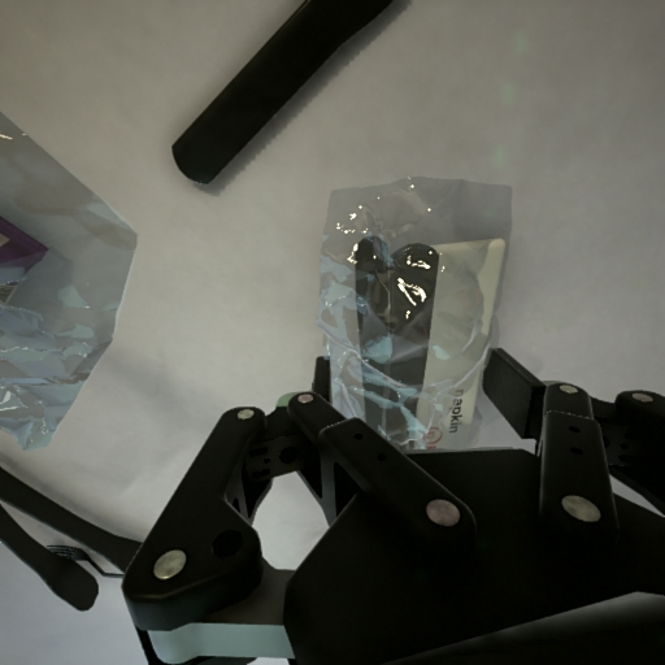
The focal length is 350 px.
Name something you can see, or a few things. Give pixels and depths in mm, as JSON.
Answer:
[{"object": "black utensil", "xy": [79, 553], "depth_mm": 285}, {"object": "black plastic knife", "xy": [314, 24], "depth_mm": 102}]

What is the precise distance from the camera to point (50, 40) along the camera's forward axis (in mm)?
106

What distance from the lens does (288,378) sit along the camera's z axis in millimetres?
186

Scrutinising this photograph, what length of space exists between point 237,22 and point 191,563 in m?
0.140

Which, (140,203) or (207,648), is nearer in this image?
(207,648)

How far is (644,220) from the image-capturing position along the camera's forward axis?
0.467ft

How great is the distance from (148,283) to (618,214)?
197 millimetres

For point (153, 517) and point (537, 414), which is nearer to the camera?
point (537, 414)

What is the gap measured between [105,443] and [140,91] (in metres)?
0.190

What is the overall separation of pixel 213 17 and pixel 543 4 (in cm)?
9.8

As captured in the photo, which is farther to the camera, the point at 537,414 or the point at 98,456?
the point at 98,456

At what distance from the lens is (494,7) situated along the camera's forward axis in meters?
0.104

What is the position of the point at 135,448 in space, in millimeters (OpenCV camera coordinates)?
(-121, 71, 215)

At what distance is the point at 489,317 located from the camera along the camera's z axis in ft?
0.445

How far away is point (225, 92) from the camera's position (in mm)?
111

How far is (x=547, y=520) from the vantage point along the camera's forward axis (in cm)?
6.5

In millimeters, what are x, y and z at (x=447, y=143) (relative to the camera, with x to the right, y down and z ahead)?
(41, -67, 125)

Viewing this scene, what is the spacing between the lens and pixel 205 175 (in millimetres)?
125
